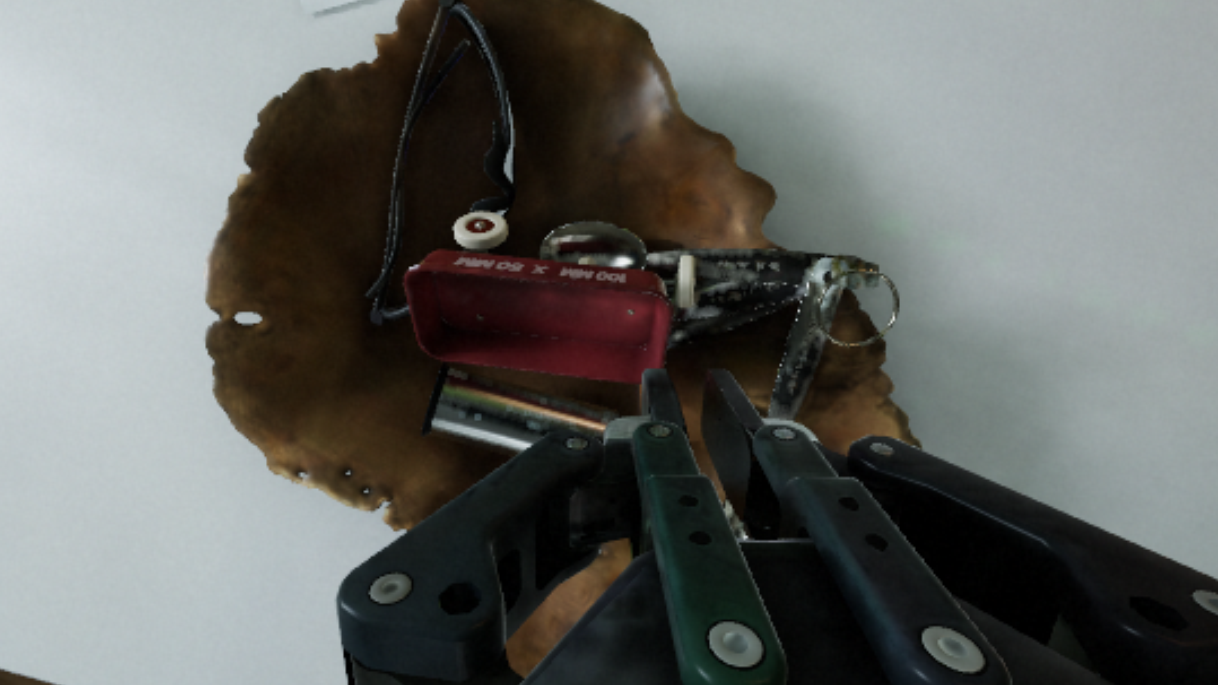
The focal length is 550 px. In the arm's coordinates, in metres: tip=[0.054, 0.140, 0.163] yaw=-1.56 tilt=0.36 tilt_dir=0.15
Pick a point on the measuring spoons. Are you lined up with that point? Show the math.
Measuring spoons: at (744, 297)
Where the gripper would land: (656, 380)
Offset right in the picture ≈ 0.032 m
Offset up in the picture ≈ 0.037 m
Picture right, in the arm's axes = (cos(yaw), sin(yaw)) = (cos(-1.56), sin(-1.56)) = (0.011, -1.000)
Picture up, in the arm's axes = (-sin(yaw), cos(yaw)) = (1.000, 0.011)
Move = offset right × picture right + offset up × picture up = 0.032 × (0.011, -1.000) + 0.037 × (1.000, 0.011) = (0.037, -0.032) m
Target = tip + move = (0.054, 0.140) + (0.037, -0.032) = (0.091, 0.108) m
Distance to move = √(0.037² + (-0.032)²) = 0.049 m
Lined up (within 0.02 m)? 0.049 ≥ 0.02, so no
